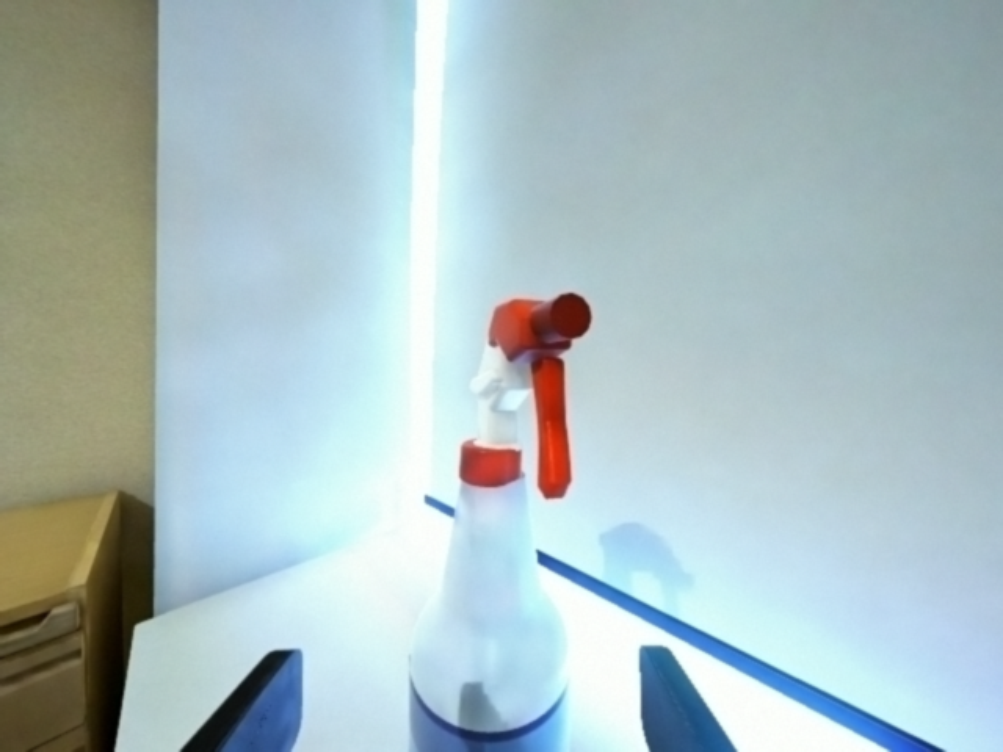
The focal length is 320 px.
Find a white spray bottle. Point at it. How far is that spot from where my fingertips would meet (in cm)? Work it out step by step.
Where the fingertips would meet: at (474, 641), depth: about 9.0 cm
White spray bottle: at (516, 679), depth: about 13.3 cm
Forward = object depth - fingertip depth = 13.3 - 9.0 = 4.3 cm
Right of the fingertips: about 1.4 cm
Down from the fingertips: about 5.1 cm
Total distance = sqrt(forward^2 + right^2 + down^2) = sqrt(4.3^2 + 1.4^2 + 5.1^2) = 6.8 cm
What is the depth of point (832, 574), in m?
0.23
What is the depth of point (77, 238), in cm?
78.9
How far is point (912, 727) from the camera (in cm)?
20.8
